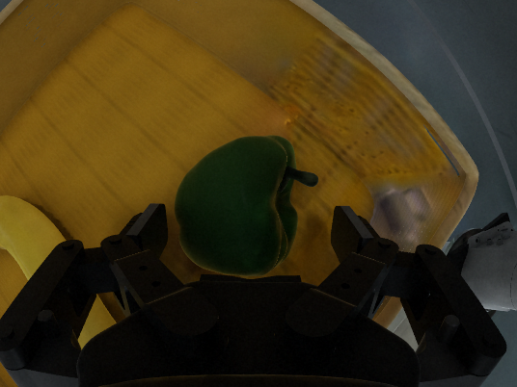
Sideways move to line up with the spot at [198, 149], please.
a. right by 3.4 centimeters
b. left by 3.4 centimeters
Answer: b
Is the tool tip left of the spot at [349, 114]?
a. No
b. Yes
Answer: b
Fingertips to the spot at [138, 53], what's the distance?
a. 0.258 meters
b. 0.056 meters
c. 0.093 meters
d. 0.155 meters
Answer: d
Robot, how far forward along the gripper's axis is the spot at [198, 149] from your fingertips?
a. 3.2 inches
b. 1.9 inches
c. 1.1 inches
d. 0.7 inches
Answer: b
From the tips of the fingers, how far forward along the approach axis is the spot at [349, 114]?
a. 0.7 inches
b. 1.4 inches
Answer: b
